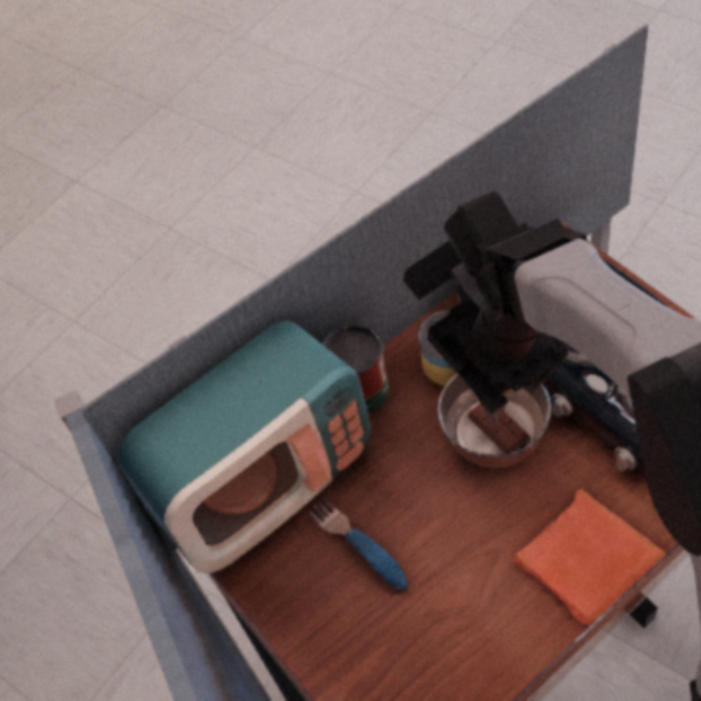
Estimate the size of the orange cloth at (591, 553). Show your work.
Actual span ≈ 10.3 cm
Endpoints: (555, 594), (622, 519)
Apparent span = √((622 − 555)² + (594 − 519)²) = 101 px
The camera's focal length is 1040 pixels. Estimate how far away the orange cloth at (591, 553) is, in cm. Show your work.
Distance = focal length × actual span / apparent span = 1040 × 10.3 / 101 = 106.1 cm
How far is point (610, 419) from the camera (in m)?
1.07
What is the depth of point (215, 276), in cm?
225.4
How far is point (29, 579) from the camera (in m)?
1.86
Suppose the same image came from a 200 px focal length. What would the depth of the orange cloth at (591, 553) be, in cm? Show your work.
Distance = focal length × actual span / apparent span = 200 × 10.3 / 101 = 20.4 cm
